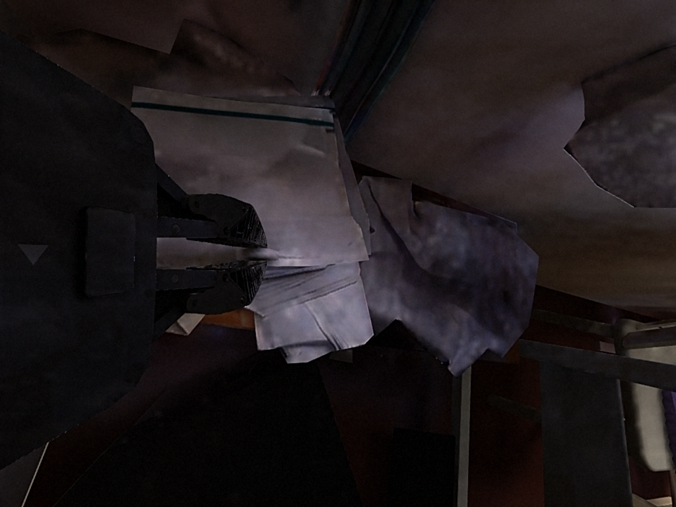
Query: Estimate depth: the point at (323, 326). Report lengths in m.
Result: Around 0.291 meters.
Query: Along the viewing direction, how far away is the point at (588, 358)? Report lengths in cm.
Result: Around 44.0 centimeters.
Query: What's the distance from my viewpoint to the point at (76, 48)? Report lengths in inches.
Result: Around 9.4 inches.
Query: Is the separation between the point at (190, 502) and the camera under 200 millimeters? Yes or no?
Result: No.
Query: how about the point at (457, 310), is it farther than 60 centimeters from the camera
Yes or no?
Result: No.
